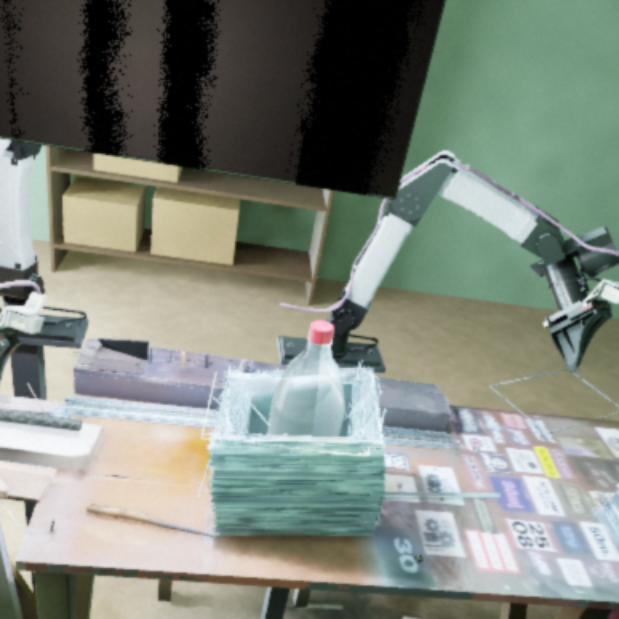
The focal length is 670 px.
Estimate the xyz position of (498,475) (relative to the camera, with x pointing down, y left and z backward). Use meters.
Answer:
(0.299, -0.337, -1.162)

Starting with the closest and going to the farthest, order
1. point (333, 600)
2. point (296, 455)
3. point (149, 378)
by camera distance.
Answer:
point (296, 455), point (149, 378), point (333, 600)

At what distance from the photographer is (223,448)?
852 mm

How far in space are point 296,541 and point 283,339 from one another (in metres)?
0.55

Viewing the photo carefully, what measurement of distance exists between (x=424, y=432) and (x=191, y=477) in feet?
1.46

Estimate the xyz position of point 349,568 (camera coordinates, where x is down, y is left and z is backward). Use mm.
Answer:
(373, -57, -922)

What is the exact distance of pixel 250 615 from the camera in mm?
1992

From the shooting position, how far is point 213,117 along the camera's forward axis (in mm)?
598

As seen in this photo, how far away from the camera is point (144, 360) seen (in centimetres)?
118.3

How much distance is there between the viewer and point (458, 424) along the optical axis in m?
1.28

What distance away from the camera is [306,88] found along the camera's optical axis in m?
0.59

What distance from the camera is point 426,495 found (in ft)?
3.55

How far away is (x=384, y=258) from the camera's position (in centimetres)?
128.3

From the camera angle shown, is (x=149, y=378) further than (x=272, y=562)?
Yes

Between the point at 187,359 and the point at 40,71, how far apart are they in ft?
2.36

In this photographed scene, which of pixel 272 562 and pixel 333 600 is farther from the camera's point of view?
pixel 333 600

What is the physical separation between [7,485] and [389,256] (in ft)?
2.51
